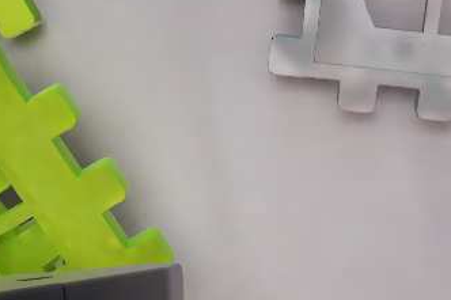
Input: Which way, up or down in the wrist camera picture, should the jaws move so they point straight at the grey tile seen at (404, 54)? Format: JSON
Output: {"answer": "up"}
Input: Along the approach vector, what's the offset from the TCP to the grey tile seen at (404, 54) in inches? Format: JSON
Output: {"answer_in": 1.5}
